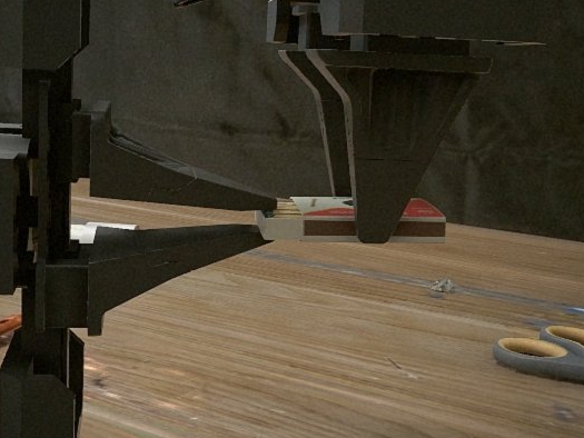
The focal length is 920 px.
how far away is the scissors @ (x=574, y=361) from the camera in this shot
562mm
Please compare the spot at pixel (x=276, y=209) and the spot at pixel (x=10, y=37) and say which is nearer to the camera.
the spot at pixel (x=10, y=37)
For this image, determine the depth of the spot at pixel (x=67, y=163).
331mm
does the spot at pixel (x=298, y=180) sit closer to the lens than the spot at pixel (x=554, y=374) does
no
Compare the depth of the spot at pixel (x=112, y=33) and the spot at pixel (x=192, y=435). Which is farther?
the spot at pixel (x=112, y=33)
